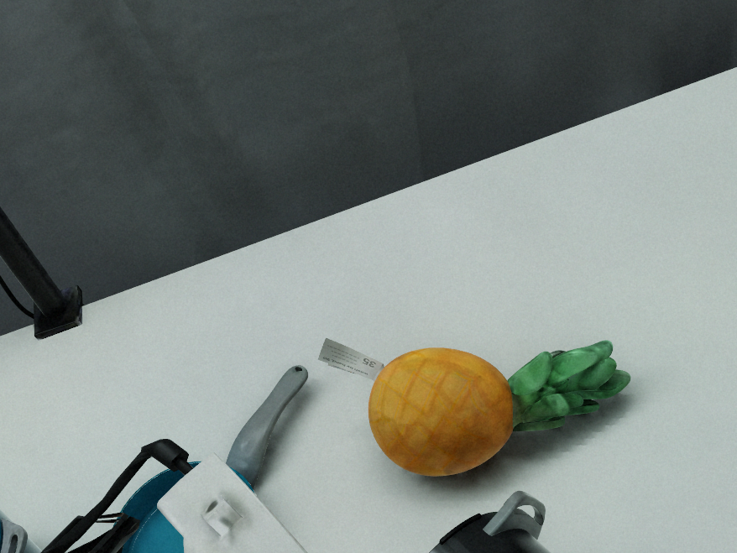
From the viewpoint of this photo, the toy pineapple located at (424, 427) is 64.2 cm away.
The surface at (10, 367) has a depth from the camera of 88.5 cm.
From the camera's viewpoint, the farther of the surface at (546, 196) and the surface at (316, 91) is the surface at (316, 91).
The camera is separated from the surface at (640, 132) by 86.1 cm.
